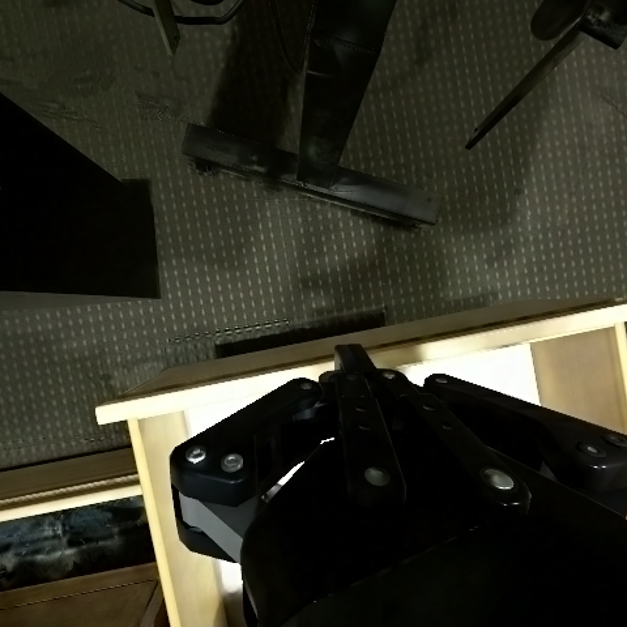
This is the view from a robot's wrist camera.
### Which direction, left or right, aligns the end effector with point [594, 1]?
Right

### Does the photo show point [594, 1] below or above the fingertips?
Above

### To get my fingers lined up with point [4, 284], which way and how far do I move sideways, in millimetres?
Left by 349 mm

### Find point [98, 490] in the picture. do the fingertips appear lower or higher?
Higher

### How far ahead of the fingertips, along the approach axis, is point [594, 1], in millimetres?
25 mm

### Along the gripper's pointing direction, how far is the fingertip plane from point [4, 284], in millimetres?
202 mm

